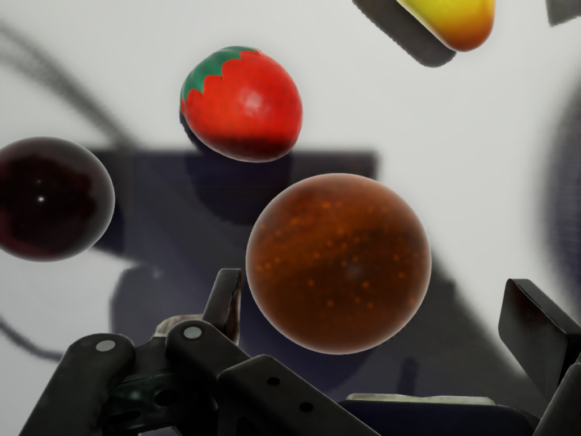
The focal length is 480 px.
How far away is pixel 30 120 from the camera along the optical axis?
21.2cm

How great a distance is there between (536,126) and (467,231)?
0.054 m

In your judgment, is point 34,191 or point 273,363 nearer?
point 273,363

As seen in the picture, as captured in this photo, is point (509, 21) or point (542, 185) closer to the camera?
point (509, 21)

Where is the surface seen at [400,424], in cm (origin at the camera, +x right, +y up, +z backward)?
(2.0, -3.8, -8.9)

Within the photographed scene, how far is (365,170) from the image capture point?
0.705 ft

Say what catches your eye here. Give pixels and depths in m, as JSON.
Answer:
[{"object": "dark purple plum", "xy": [43, 204], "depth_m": 0.174}, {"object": "orange fruit", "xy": [363, 277], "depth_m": 0.157}, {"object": "small red fruit", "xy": [245, 84], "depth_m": 0.164}]

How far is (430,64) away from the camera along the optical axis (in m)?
0.199

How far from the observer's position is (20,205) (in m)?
0.172

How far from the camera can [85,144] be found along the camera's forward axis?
21.5 cm

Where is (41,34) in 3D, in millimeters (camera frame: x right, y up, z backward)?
(-103, 76, -200)

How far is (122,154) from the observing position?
0.216 m

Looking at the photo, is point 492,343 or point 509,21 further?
point 492,343

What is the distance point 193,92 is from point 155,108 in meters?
0.045

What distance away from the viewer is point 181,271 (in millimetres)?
234

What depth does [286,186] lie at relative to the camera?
219 millimetres

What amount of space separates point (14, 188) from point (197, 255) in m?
0.085

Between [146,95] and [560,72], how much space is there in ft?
0.568
